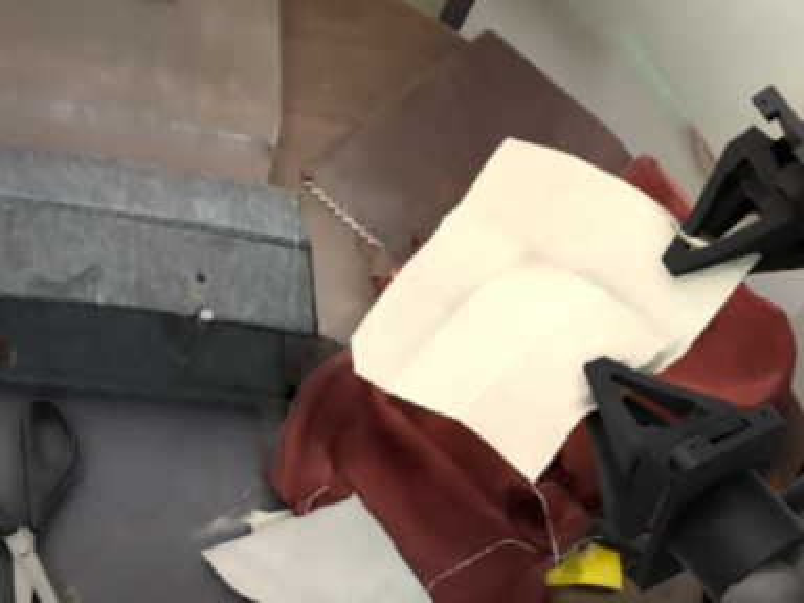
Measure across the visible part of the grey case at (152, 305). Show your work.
Actual span: about 14.0 cm
Opposite edges: (144, 393), (167, 165)
Span in the image = sqrt((167 - 144)^2 + (393 - 165)^2) = 229 px
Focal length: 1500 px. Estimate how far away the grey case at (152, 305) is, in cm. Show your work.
Distance from the camera = focal length * actual span / span in the image = 1500 * 14.0 / 229 = 91.7 cm
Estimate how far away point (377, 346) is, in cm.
83.6
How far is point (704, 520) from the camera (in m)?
0.709
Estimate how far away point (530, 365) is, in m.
0.793
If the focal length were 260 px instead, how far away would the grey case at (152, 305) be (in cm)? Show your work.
Distance from the camera = focal length * actual span / span in the image = 260 * 14.0 / 229 = 15.9 cm
